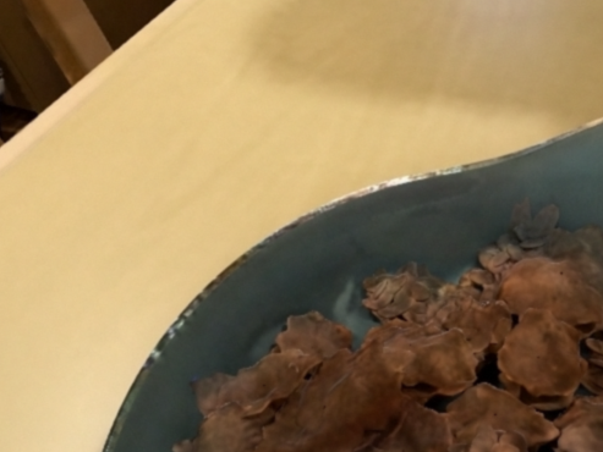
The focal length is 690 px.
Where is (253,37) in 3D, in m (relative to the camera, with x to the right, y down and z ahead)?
(-0.026, -0.102, 0.370)

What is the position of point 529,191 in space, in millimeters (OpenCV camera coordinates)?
(69, -11, 207)

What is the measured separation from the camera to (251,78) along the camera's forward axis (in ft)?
1.121

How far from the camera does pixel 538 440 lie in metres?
0.169

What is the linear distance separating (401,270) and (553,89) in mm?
120

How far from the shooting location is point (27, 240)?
29.6cm

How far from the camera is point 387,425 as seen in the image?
176 millimetres

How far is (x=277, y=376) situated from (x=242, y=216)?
3.57 inches

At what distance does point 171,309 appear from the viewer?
0.250 metres

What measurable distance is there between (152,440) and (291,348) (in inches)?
1.75

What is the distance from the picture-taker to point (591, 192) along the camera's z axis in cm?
19.8

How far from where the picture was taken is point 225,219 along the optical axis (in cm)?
27.6

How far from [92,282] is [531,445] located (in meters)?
0.171

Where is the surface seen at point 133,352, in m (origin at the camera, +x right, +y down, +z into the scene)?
(-0.056, 0.042, 0.241)

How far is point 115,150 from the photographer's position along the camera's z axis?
1.069 feet

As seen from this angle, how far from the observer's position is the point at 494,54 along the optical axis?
0.308 metres

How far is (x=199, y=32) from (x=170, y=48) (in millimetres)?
19

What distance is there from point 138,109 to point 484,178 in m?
0.198
